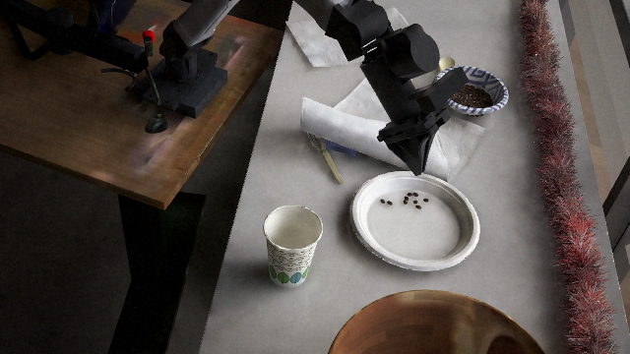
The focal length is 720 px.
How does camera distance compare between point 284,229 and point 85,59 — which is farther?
point 85,59

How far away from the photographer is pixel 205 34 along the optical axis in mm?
1359

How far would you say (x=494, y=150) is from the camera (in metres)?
1.40

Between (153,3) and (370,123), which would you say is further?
(153,3)

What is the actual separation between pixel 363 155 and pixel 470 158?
20.5 cm

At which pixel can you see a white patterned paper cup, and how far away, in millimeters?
(288, 237), 1142 millimeters

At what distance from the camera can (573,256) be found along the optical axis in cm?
118.3

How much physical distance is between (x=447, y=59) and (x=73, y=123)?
79.9cm

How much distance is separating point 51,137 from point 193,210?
78.7 centimetres

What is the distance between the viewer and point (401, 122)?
3.591 feet

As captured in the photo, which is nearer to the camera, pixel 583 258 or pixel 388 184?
pixel 583 258

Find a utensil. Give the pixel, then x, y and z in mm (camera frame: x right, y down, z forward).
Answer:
(319, 146), at (8, -58, 1357)

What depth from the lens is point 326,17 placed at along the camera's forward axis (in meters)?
1.07

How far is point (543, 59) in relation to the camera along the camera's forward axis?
151.9cm

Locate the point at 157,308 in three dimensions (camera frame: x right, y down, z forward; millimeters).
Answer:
(-417, 347, 1906)

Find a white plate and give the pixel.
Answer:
[437,238]

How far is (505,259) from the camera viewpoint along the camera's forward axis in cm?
121.1

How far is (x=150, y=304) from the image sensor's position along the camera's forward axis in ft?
6.28

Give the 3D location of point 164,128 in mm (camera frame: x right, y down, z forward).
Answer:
(-286, -93, 1376)

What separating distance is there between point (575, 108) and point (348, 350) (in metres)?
0.83
